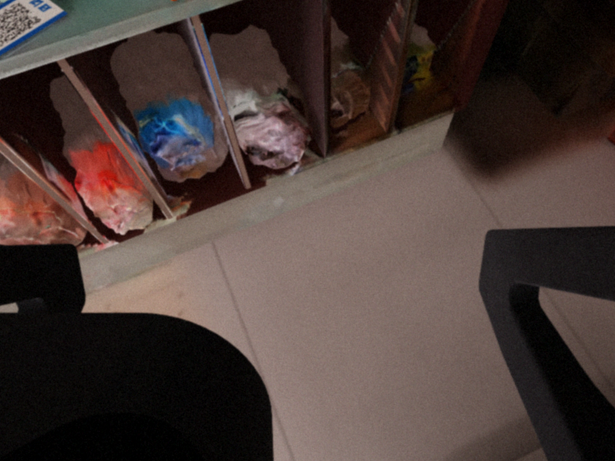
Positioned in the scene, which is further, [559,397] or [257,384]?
[559,397]

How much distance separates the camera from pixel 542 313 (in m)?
0.087

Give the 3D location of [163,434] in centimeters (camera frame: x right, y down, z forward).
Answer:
(-0.7, 1.1, 2.4)

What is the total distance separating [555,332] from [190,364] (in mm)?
82

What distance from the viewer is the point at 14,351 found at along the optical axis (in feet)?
0.064

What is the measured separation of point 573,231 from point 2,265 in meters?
0.090

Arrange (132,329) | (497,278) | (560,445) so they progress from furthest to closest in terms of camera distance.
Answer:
(497,278)
(560,445)
(132,329)

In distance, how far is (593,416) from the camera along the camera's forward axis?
0.072 meters

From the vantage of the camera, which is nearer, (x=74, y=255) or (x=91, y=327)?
(x=91, y=327)

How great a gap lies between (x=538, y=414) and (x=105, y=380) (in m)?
0.082

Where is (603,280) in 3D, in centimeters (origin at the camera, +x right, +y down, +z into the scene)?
(4.0, 0.7, 6.2)

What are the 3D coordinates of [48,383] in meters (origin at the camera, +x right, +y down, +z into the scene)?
(-0.010, 0.006, 0.017)

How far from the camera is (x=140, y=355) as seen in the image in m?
0.019

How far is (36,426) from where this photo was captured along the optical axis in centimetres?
1.5

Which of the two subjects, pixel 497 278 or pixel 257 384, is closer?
pixel 257 384

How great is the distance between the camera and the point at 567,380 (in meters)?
0.077

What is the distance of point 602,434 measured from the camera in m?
0.070

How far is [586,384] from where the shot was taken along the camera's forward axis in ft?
0.250

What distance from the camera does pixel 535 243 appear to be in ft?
0.257

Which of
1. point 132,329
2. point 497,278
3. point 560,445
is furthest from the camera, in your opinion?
point 497,278

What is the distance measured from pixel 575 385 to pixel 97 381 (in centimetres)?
8.1

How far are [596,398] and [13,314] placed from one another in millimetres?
83
